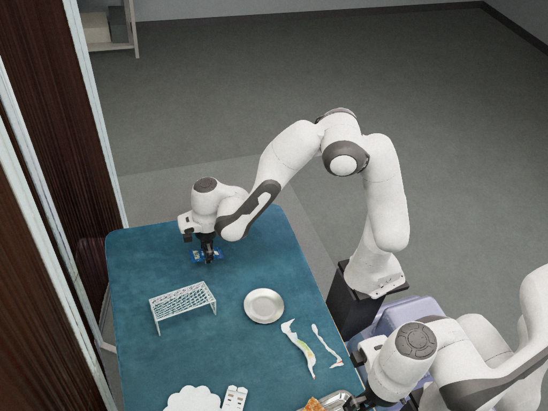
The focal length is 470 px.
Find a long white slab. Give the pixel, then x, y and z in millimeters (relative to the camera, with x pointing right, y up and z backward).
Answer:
(234, 402), at (-112, -560, -1324)

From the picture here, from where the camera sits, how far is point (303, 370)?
4.669 ft

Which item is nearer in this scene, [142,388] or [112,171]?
[142,388]

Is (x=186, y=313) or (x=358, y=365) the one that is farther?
(x=186, y=313)

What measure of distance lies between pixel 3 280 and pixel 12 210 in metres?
0.16

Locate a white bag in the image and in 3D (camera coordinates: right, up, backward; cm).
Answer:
[305, 350], at (9.7, -44.9, -144.4)

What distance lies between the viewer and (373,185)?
4.216ft

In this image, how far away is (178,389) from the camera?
1.34 m

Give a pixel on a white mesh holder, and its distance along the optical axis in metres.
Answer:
(150, 302), 1.478 metres

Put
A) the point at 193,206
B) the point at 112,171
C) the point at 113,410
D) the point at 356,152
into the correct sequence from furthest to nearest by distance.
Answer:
the point at 112,171 → the point at 113,410 → the point at 193,206 → the point at 356,152

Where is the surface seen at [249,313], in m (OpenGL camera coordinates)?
(-0.082, -0.356, -1.527)

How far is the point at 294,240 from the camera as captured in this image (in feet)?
5.82

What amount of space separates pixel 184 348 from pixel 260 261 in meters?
0.42

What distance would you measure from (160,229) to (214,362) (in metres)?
0.56

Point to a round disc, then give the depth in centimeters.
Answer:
(260,309), 155.3 centimeters

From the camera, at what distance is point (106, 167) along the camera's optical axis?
221.0 centimetres

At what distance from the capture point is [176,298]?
148.7 cm

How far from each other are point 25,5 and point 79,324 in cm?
90.5

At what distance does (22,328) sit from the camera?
0.78m

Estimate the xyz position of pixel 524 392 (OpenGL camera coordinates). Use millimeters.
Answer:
(552, -412, -1027)

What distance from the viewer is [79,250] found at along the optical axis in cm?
187.5
